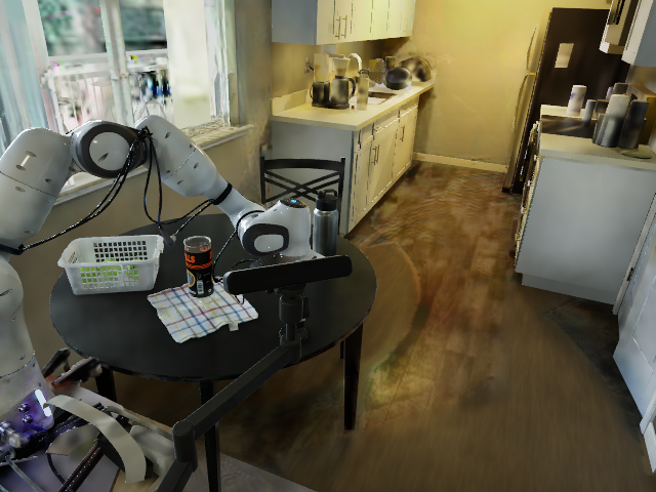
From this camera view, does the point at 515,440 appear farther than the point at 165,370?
Yes

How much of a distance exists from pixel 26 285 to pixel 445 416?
5.963 feet

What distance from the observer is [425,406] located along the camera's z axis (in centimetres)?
214.9

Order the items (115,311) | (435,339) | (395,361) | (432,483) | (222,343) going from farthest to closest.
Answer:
(435,339) → (395,361) → (432,483) → (115,311) → (222,343)

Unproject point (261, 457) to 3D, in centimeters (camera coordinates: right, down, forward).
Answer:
(-26.0, 83.2, 186.5)

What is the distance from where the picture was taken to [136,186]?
229.4cm

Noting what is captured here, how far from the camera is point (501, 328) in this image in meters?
2.721

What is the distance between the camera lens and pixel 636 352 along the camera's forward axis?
2.266 meters

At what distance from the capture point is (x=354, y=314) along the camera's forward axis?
1.441 m

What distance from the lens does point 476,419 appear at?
2091mm

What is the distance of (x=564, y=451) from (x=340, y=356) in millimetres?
1057

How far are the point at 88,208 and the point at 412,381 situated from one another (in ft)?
5.503

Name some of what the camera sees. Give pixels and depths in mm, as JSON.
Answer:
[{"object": "black chair", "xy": [337, 165], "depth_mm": 2505}, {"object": "white plastic basket", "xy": [85, 248], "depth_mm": 1577}, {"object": "clear tennis ball can", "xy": [199, 294], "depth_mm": 1383}]

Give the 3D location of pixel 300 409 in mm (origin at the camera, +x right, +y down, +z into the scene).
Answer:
(-120, 724, 2100)

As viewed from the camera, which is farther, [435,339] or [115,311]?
[435,339]

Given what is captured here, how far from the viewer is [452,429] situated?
2.033 m

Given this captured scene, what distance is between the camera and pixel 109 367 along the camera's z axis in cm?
119.7

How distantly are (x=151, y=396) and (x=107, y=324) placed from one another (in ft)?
3.042
